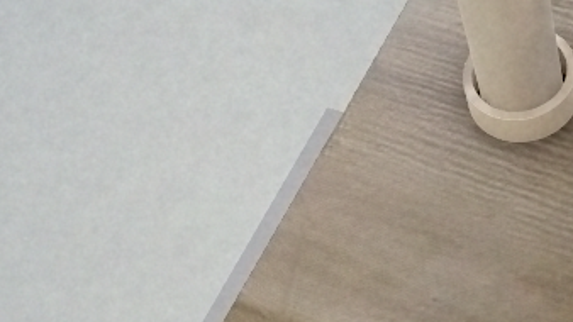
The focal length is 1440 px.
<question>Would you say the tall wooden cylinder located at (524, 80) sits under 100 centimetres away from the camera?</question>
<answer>Yes.</answer>
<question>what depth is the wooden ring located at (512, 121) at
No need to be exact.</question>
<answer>50 centimetres.</answer>
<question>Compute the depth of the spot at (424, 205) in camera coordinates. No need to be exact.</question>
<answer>51 centimetres.</answer>
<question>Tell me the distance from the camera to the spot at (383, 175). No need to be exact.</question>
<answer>52 centimetres.</answer>
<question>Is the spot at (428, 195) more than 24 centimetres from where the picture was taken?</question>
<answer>Yes.</answer>
